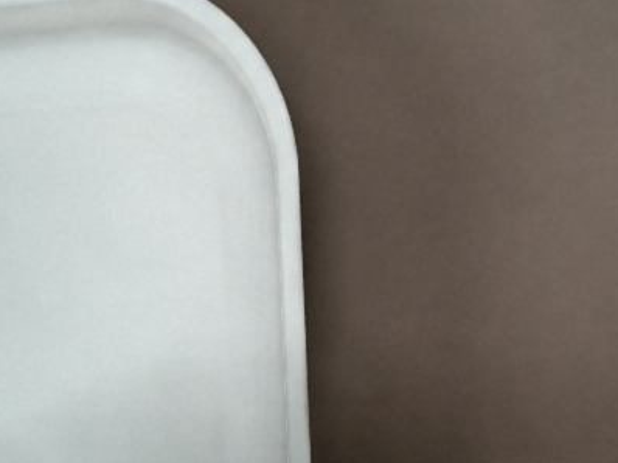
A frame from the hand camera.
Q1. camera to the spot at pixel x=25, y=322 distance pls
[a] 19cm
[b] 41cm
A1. [a]

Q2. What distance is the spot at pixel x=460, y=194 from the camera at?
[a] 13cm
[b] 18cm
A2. [b]

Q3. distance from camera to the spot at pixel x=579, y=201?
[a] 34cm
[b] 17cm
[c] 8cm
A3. [b]

